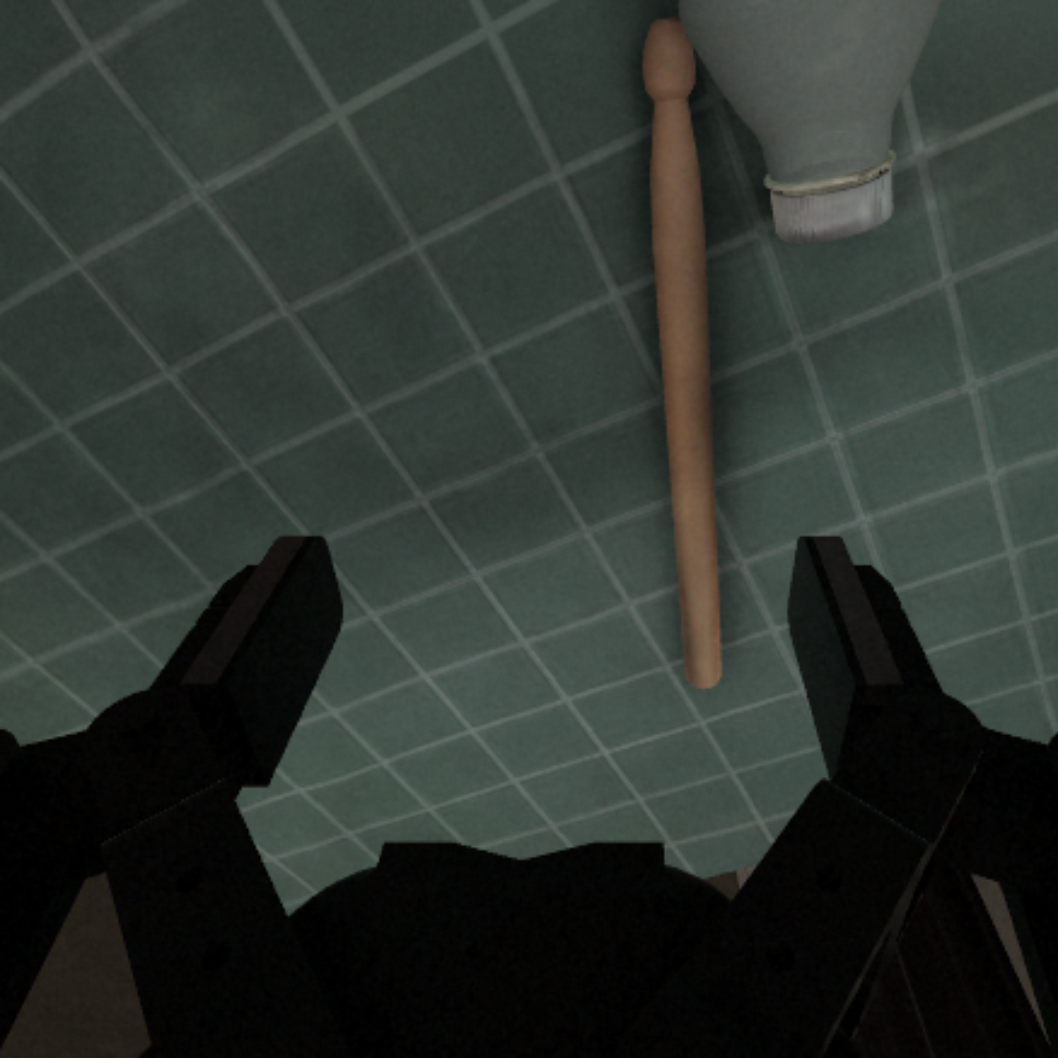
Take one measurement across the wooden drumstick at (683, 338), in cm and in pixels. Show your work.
Physical size ≈ 23.0 cm
Opposite edges: (666, 19), (703, 688)
Apparent size = √((703 - 666)² + (688 - 19)²) = 670 px
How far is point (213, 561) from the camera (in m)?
0.287
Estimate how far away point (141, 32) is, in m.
0.194
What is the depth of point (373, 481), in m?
0.270
